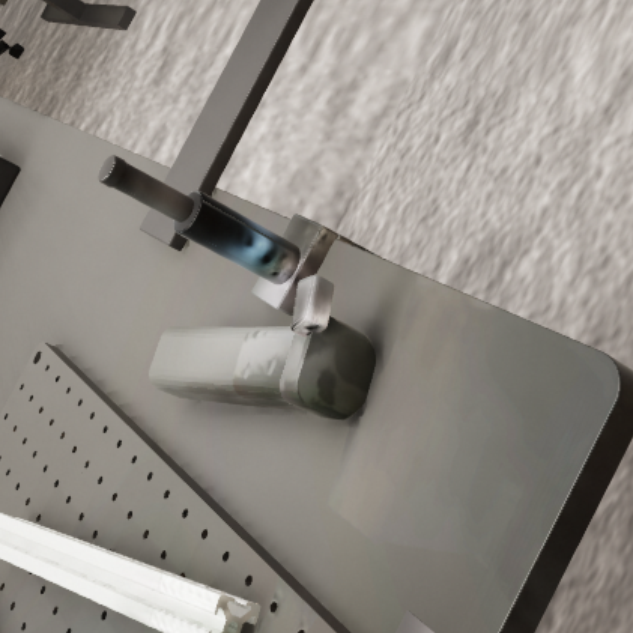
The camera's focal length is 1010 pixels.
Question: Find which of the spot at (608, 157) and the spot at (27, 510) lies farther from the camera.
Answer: the spot at (608, 157)

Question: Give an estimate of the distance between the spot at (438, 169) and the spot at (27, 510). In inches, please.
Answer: 46.4 in

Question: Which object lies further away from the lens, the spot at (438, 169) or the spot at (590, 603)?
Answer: the spot at (438, 169)

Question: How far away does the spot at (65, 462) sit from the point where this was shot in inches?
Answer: 27.3 in

